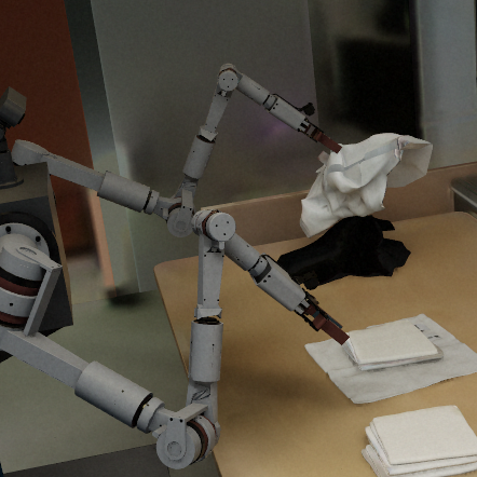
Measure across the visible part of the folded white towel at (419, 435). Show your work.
Actual span ≈ 16.3 cm
Edges: (377, 440), (471, 429)
Span in the image = √((471 − 377)² + (440 − 429)²) = 95 px
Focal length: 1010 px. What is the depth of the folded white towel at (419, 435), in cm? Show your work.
Distance = focal length × actual span ÷ span in the image = 1010 × 16.3 ÷ 95 = 173.3 cm
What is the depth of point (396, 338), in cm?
214.1
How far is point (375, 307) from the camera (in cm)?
237.4
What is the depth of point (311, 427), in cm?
190.8
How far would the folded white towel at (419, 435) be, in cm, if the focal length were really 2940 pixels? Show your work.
Distance = focal length × actual span ÷ span in the image = 2940 × 16.3 ÷ 95 = 504.4 cm
